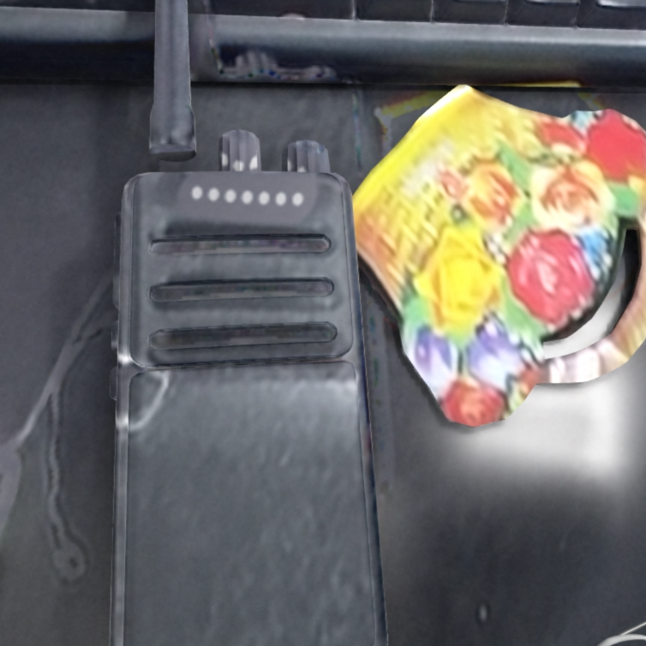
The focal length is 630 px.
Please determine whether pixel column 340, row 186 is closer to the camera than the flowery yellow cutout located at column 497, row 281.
Yes.
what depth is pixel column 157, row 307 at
131 mm.
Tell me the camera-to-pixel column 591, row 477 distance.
167 mm.
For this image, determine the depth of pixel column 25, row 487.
148 mm.
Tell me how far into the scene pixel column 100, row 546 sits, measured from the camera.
146 mm.
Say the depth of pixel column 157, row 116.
146 mm.
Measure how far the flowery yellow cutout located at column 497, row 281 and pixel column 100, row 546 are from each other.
120 mm.
